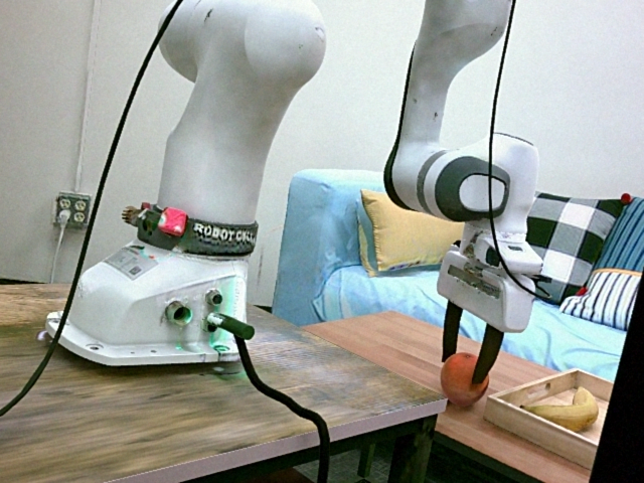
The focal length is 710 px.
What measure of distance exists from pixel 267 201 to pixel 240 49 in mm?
2002

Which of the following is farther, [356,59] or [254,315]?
[356,59]

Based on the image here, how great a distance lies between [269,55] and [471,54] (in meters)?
0.37

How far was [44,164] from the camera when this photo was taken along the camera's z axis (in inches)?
97.38

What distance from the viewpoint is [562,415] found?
99.6 centimetres

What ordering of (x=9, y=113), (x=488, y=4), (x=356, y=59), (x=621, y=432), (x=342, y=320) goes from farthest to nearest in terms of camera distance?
(x=356, y=59) → (x=9, y=113) → (x=342, y=320) → (x=488, y=4) → (x=621, y=432)

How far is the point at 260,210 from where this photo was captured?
266.3 cm

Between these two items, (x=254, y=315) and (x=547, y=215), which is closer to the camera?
(x=254, y=315)

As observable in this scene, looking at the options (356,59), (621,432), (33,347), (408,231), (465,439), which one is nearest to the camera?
(621,432)

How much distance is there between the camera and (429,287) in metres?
1.90

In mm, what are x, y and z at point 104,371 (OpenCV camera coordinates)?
(-214, 128, 697)

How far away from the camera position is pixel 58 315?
0.76 meters

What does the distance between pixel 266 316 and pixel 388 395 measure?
0.27m

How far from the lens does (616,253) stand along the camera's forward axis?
1.87 meters

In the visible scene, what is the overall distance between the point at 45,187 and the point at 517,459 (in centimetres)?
205.1

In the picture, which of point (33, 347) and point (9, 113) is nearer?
point (33, 347)

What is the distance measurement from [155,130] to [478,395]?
181.0 centimetres

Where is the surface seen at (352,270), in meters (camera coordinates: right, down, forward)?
(0.084, 0.079, 1.952)

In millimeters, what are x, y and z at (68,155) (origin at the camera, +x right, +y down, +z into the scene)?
(-886, -301, 2484)

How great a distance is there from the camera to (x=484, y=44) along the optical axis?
0.91 metres

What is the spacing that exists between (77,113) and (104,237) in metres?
0.45

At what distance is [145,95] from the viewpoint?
249.3 cm

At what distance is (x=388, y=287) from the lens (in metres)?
1.85
